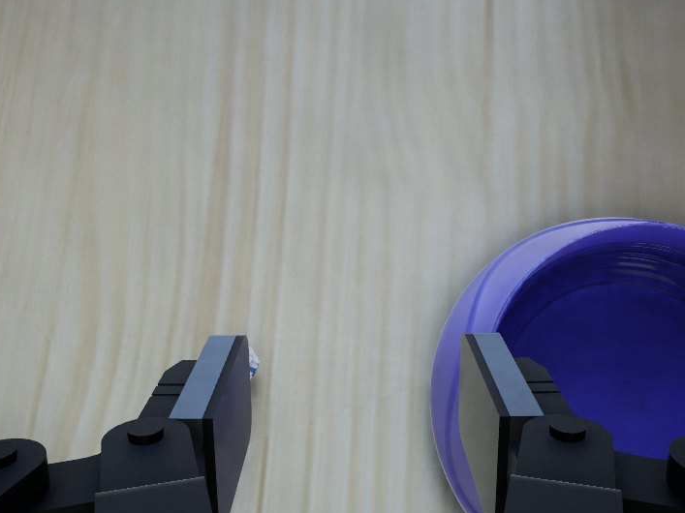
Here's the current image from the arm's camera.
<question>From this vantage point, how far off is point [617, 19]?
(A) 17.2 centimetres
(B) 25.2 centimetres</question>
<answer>(B)</answer>
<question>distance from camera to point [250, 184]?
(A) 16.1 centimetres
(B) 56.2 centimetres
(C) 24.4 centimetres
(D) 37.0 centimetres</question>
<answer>(C)</answer>
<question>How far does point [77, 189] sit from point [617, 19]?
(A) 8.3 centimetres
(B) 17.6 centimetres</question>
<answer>(B)</answer>
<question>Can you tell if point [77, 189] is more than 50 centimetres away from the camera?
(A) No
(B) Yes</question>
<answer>(A)</answer>
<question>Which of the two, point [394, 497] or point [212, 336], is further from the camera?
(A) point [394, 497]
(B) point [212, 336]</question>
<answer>(A)</answer>
